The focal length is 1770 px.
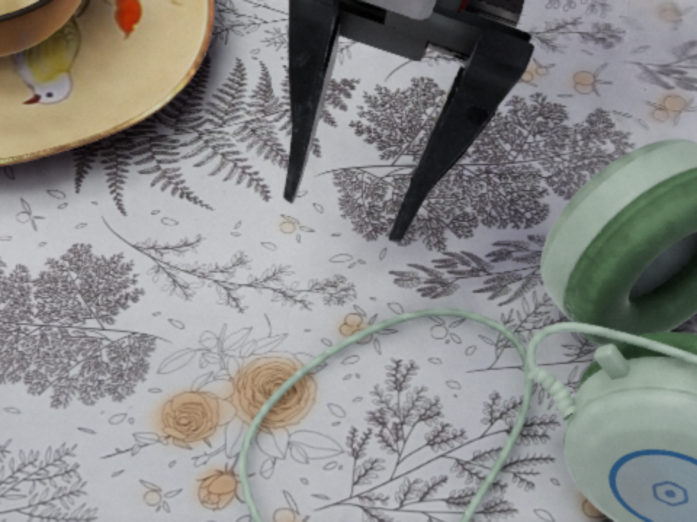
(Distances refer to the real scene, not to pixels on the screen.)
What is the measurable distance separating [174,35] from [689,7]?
0.912 ft

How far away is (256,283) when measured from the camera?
860 mm

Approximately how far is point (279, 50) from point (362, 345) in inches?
7.32

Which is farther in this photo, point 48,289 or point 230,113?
point 230,113

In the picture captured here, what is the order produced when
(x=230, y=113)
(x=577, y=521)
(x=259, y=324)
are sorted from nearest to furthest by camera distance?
(x=577, y=521), (x=259, y=324), (x=230, y=113)

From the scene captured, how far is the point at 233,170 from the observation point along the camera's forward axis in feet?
2.94

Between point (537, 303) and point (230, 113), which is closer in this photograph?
point (537, 303)

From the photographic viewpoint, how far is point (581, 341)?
2.774ft

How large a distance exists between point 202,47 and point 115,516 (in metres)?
0.25

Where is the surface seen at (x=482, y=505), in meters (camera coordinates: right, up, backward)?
(0.060, -0.110, -0.798)

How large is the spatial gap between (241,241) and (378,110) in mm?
107

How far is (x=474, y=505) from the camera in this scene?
79.3cm

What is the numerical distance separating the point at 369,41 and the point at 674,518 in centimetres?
24.9

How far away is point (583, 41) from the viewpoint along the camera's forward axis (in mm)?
946

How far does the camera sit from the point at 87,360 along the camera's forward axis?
835mm

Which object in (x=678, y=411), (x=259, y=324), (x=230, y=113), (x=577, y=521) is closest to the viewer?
(x=678, y=411)

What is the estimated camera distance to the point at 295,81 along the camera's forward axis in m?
0.75

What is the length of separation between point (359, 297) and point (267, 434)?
0.09 meters

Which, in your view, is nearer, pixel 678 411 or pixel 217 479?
pixel 678 411

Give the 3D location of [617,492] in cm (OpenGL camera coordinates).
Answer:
(11.4, -9.8, -75.5)

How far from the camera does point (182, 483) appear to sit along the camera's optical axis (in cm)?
80.1

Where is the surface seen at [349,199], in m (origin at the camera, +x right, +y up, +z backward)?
(0.000, 0.031, -0.888)

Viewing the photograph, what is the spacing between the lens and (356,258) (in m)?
0.87
